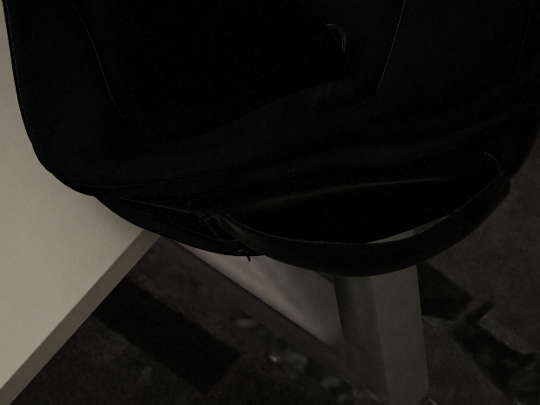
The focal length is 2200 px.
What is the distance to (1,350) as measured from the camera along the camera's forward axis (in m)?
1.20

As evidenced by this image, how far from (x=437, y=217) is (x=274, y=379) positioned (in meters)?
0.89

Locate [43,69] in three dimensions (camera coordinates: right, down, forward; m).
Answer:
(-0.119, -0.070, 1.153)

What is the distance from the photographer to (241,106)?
1118 millimetres

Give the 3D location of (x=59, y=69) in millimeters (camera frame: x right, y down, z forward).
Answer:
(-110, -70, 1150)

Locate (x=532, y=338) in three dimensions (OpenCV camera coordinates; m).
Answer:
(0.242, 0.125, 2.033)

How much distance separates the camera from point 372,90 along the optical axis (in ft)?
3.66

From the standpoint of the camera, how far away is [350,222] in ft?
3.85

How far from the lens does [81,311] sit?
1218mm

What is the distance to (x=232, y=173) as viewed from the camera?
1116 millimetres

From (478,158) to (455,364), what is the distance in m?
0.91

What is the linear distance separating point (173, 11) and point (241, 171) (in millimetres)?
89

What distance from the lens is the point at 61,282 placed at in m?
1.22

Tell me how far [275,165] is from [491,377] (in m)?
0.94

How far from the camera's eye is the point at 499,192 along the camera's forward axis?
45.33 inches

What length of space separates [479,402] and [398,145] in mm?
919

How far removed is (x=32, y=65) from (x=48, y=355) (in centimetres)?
16.8

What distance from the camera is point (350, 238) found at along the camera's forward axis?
1184mm
